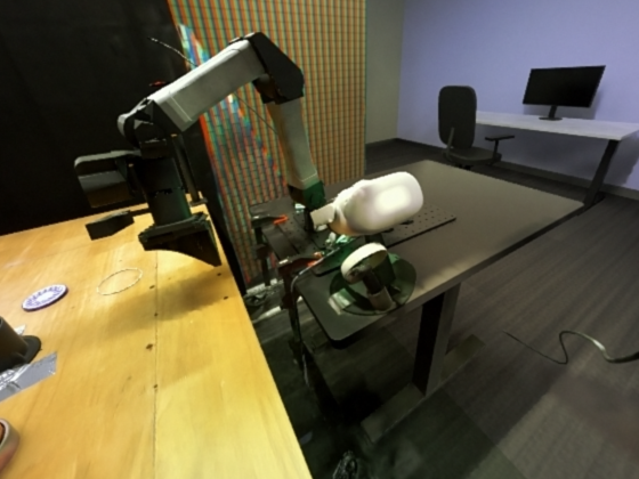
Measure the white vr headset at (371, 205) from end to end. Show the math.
True size: about 20.9 cm
Endpoints: (313, 223), (421, 190)
Size in the image = sqrt((421 - 313)^2 + (223 - 190)^2) = 113 px
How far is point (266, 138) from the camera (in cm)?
135.8
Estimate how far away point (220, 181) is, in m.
1.325
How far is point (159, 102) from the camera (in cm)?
37.4
